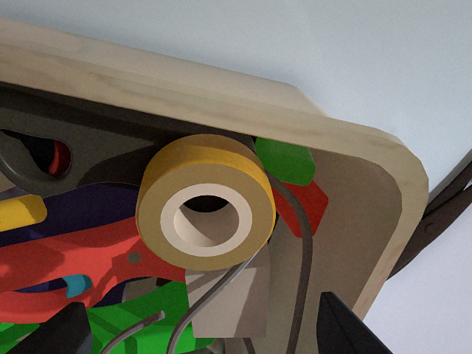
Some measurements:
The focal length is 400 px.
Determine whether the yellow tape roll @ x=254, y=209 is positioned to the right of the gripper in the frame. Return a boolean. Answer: True
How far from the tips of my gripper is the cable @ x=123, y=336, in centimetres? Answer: Roughly 7.6 cm.
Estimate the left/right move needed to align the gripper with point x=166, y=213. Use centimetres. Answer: Left by 1.3 cm.
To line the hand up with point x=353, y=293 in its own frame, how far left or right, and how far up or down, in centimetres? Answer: Right by 4.5 cm and down by 1.4 cm.
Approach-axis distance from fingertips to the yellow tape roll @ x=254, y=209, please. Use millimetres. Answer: Roughly 31 mm.
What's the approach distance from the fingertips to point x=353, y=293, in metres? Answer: Roughly 0.021 m.
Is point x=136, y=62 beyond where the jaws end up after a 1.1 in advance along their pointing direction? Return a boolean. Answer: True
